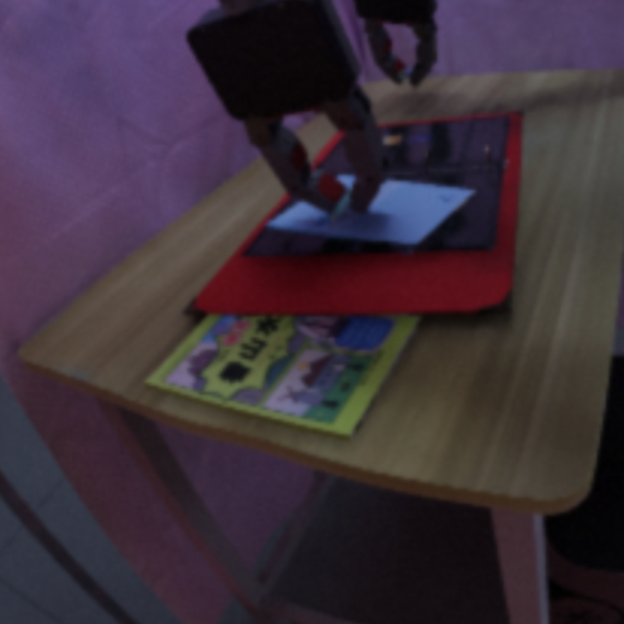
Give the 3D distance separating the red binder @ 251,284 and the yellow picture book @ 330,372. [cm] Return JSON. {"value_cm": 17.3}
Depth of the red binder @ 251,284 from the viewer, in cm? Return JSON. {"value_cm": 62.4}
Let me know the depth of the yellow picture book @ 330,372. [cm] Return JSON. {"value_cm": 48.8}
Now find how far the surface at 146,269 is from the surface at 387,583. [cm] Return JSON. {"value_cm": 75.5}
